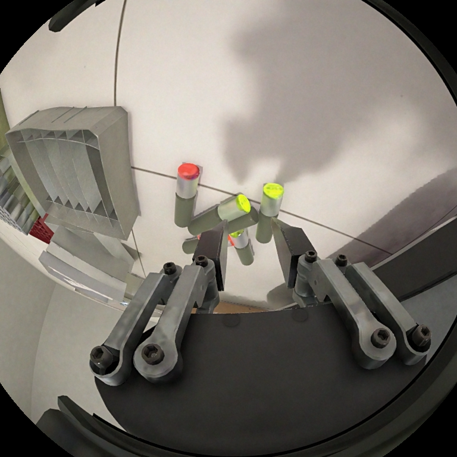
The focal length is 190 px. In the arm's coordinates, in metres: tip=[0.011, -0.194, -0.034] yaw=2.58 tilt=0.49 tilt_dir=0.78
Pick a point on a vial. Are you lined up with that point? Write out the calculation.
Vial: at (272, 197)
Spot straight below the gripper: (252, 179)
Gap right in the picture ≈ 0.018 m
Gap up in the picture ≈ -0.006 m
Picture right, in the arm's axes = (cos(yaw), sin(yaw)) = (cos(2.58), sin(2.58)) = (-0.846, 0.533)
Picture up, in the arm's axes = (-sin(yaw), cos(yaw)) = (-0.533, -0.846)
Move = gap right · picture right + gap up · picture up = 0.018 · (-0.846, 0.533) + (-0.006) · (-0.533, -0.846) = (-0.012, 0.015) m
Target = tip + move = (0.011, -0.194) + (-0.012, 0.015) = (-0.001, -0.179) m
Length of the move = √((-0.012)² + 0.015²) = 0.019 m
Lined up (within 0.02 m)? 0.019 < 0.02, so yes
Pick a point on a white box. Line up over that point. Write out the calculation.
White box: at (61, 239)
Spot straight below the gripper: (252, 179)
Gap right in the picture ≈ -0.294 m
Gap up in the picture ≈ -0.055 m
Picture right, in the arm's axes = (cos(yaw), sin(yaw)) = (cos(2.58), sin(2.58)) = (-0.846, 0.533)
Picture up, in the arm's axes = (-sin(yaw), cos(yaw)) = (-0.533, -0.846)
Move = gap right · picture right + gap up · picture up = -0.294 · (-0.846, 0.533) + (-0.055) · (-0.533, -0.846) = (0.278, -0.110) m
Target = tip + move = (0.011, -0.194) + (0.278, -0.110) = (0.289, -0.304) m
Length of the move = √(0.278² + (-0.110)²) = 0.299 m
Lined up before the move (within 0.02 m)? 0.299 ≥ 0.02, so no
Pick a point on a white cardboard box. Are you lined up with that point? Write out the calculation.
White cardboard box: at (49, 259)
Spot straight below the gripper: (252, 179)
Gap right in the picture ≈ -0.296 m
Gap up in the picture ≈ -0.053 m
Picture right, in the arm's axes = (cos(yaw), sin(yaw)) = (cos(2.58), sin(2.58)) = (-0.846, 0.533)
Picture up, in the arm's axes = (-sin(yaw), cos(yaw)) = (-0.533, -0.846)
Move = gap right · picture right + gap up · picture up = -0.296 · (-0.846, 0.533) + (-0.053) · (-0.533, -0.846) = (0.279, -0.113) m
Target = tip + move = (0.011, -0.194) + (0.279, -0.113) = (0.290, -0.307) m
Length of the move = √(0.279² + (-0.113)²) = 0.301 m
Lined up (within 0.02 m)? 0.301 ≥ 0.02, so no
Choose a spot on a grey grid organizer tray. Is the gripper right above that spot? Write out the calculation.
Grey grid organizer tray: at (55, 156)
Spot straight below the gripper: (252, 179)
Gap right in the picture ≈ -0.193 m
Gap up in the picture ≈ 0.068 m
Picture right, in the arm's axes = (cos(yaw), sin(yaw)) = (cos(2.58), sin(2.58)) = (-0.846, 0.533)
Picture up, in the arm's axes = (-sin(yaw), cos(yaw)) = (-0.533, -0.846)
Move = gap right · picture right + gap up · picture up = -0.193 · (-0.846, 0.533) + 0.068 · (-0.533, -0.846) = (0.127, -0.160) m
Target = tip + move = (0.011, -0.194) + (0.127, -0.160) = (0.138, -0.354) m
Length of the move = √(0.127² + (-0.160)²) = 0.204 m
Lined up (within 0.02 m)? 0.204 ≥ 0.02, so no
